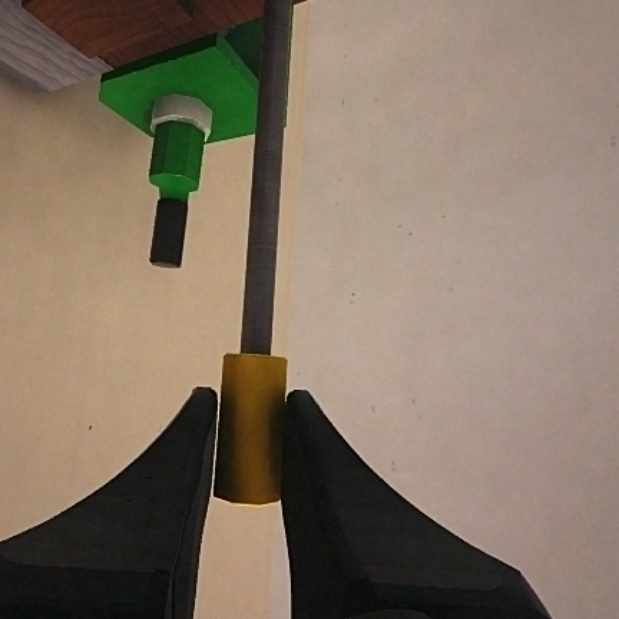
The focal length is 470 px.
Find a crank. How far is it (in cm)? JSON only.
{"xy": [172, 139], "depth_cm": 20.3}
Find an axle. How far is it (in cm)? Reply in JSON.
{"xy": [241, 423], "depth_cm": 11.1}
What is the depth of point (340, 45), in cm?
50.4
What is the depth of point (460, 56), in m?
0.43
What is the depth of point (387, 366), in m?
0.41
